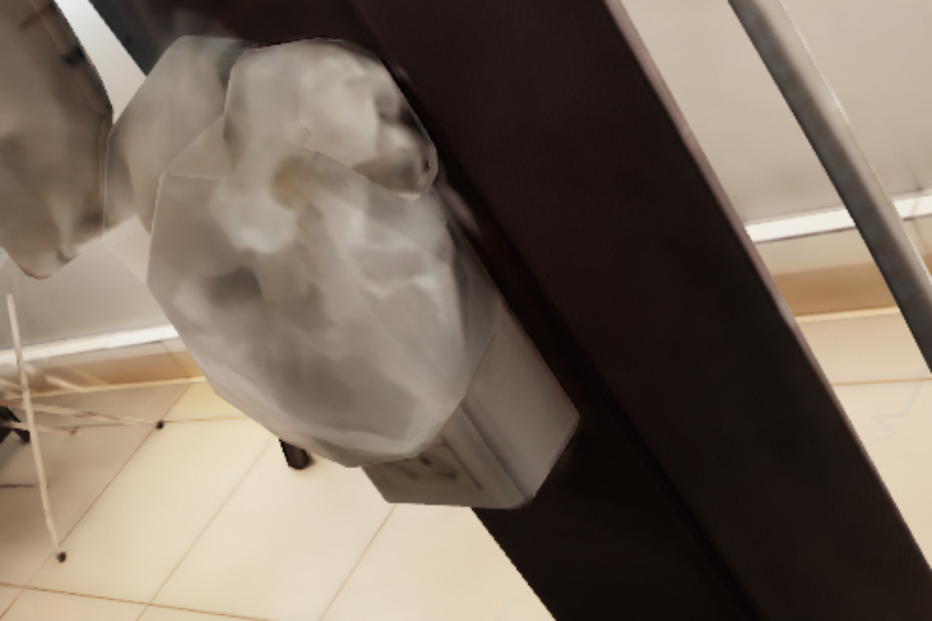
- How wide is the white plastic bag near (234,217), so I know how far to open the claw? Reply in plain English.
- Looks like 6 in.
